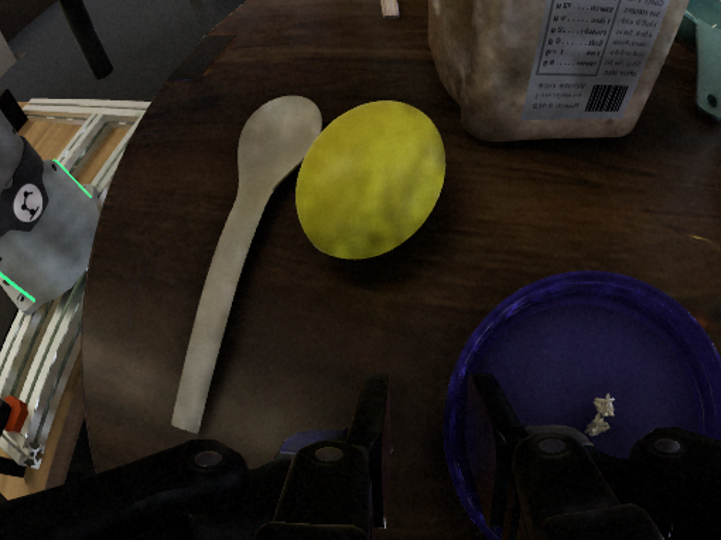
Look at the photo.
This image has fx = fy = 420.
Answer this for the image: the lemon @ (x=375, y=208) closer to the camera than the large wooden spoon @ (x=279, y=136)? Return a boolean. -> True
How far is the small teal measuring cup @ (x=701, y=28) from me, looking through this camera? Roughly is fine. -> Measured from the camera, the small teal measuring cup @ (x=701, y=28) is 17 centimeters away.
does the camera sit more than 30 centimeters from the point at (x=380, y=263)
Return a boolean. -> False
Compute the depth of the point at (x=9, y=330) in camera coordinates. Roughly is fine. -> Seen from the camera, the point at (x=9, y=330) lies at a depth of 39 centimeters.
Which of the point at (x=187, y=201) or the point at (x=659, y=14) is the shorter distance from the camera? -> Out of the point at (x=187, y=201) and the point at (x=659, y=14), closest to the camera is the point at (x=659, y=14).
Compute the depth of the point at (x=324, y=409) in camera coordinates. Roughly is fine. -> The distance between the lens and the point at (x=324, y=409) is 13 centimeters.
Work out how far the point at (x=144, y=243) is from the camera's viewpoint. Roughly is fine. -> The point at (x=144, y=243) is at a depth of 16 centimeters.
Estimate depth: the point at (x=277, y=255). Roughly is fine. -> The point at (x=277, y=255) appears at a camera distance of 15 centimeters.
